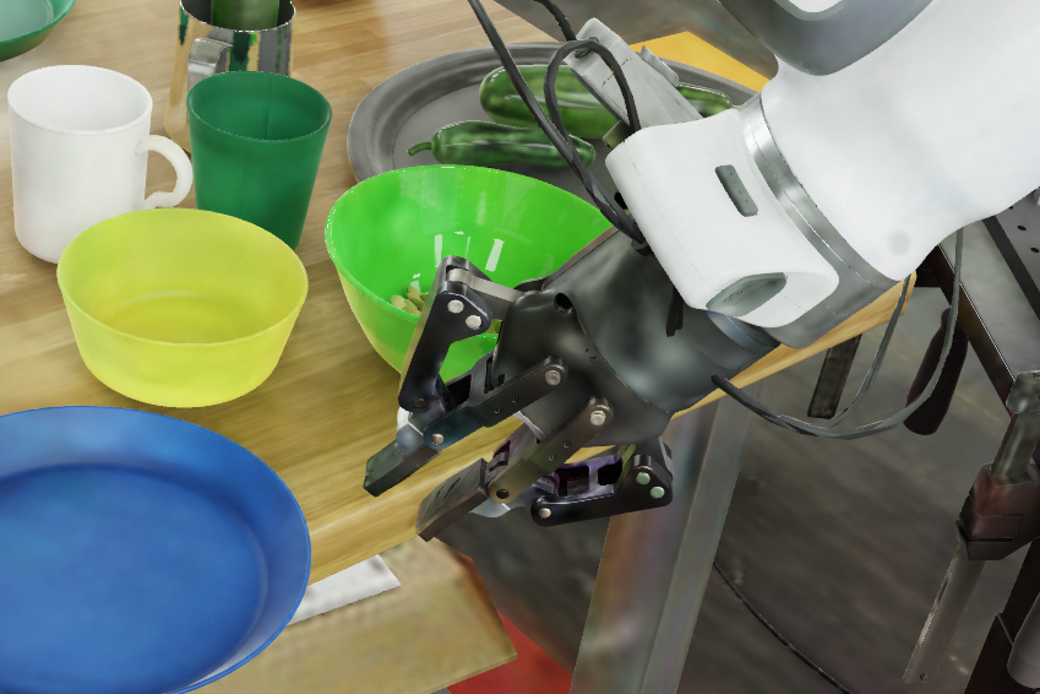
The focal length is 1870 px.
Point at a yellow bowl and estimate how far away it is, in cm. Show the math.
Position in the image: (147, 277)
Endpoints: (66, 307), (301, 307)
Span in the image = 301 - 66 = 235 px
True span ≈ 11.6 cm
Depth = focal length · true span / span in the image = 1870 · 11.6 / 235 = 92.3 cm
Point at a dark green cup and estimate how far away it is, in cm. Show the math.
Position in the image: (239, 163)
Endpoints: (189, 137), (318, 171)
Span in the image = √((318 - 189)² + (171 - 137)²) = 133 px
True span ≈ 6.8 cm
Depth = focal length · true span / span in the image = 1870 · 6.8 / 133 = 95.6 cm
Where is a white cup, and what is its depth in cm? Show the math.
Position in the image: (99, 178)
Endpoints: (12, 183), (150, 114)
Span in the image = √((150 - 12)² + (183 - 114)²) = 154 px
True span ≈ 8.1 cm
Depth = focal length · true span / span in the image = 1870 · 8.1 / 154 = 98.4 cm
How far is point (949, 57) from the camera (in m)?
0.626
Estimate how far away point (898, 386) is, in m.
2.415
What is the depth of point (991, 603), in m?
2.091
